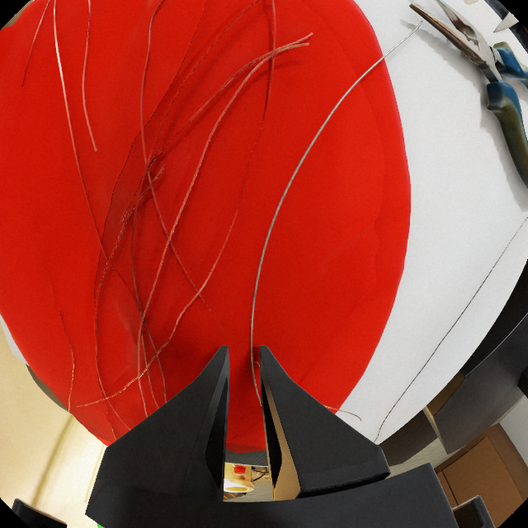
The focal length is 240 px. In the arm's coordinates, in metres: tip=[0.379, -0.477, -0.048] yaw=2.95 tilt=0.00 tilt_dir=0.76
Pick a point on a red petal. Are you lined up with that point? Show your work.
Red petal: at (326, 290)
Where the gripper would land: (244, 340)
Offset right in the image ≈ 0.038 m
Offset up in the image ≈ 0.029 m
Image right, in the arm's axes = (cos(yaw), sin(yaw)) = (cos(2.95), sin(2.95)) = (-0.982, 0.190)
Image up, in the arm's axes = (-sin(yaw), cos(yaw)) = (-0.190, -0.982)
Move = offset right · image right + offset up · image up = 0.038 · (-0.982, 0.190) + 0.029 · (-0.190, -0.982) = (-0.043, -0.021) m
Target = tip + move = (0.379, -0.477) + (-0.043, -0.021) = (0.336, -0.498) m
Length of the move = √((-0.043)² + (-0.021)²) = 0.048 m
Lined up (within 0.02 m)? 0.048 ≥ 0.02, so no
